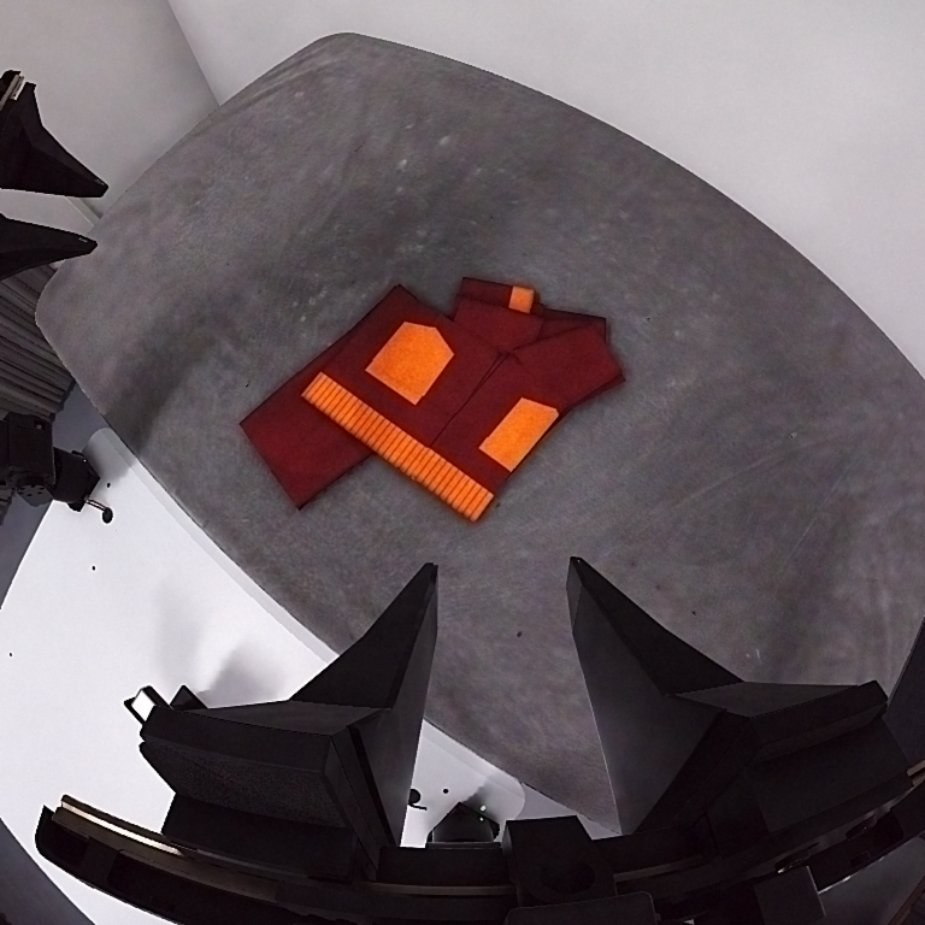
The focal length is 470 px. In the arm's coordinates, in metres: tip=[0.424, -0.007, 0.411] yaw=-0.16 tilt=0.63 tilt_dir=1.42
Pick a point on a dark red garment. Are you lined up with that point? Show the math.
Dark red garment: at (445, 387)
Going straight down, the gripper lands at: (475, 559)
Offset right in the image ≈ -0.030 m
Offset up in the image ≈ 0.169 m
Image right, in the arm's axes = (cos(yaw), sin(yaw)) = (cos(-0.16), sin(-0.16)) = (0.987, -0.159)
Image up, in the arm's axes = (-sin(yaw), cos(yaw)) = (0.159, 0.987)
Move = offset right × image right + offset up × image up = -0.030 × (0.987, -0.159) + 0.169 × (0.159, 0.987) = (-0.003, 0.172) m
New position = tip + move = (0.424, -0.007) + (-0.003, 0.172) = (0.421, 0.165) m
Distance to move = √((-0.003)² + 0.172²) = 0.172 m
Lined up (within 0.02 m)? 0.172 ≥ 0.02, so no
